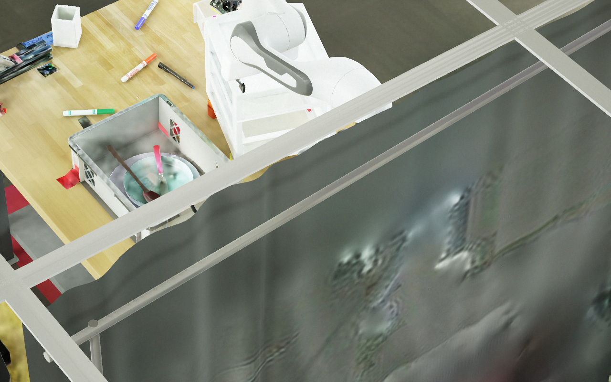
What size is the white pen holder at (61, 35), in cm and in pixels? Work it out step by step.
True size ~ 11.8 cm
Edge pixels: (66, 5), (66, 47)
Size in pixels = 47 - 5 = 42 px
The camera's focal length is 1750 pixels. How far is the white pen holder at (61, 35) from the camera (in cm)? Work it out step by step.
Depth = focal length * true size / size in pixels = 1750 * 11.8 / 42 = 491.7 cm
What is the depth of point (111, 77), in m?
4.849
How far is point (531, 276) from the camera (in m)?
4.202
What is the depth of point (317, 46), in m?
4.503
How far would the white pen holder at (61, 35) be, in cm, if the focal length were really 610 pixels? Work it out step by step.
Depth = focal length * true size / size in pixels = 610 * 11.8 / 42 = 171.4 cm
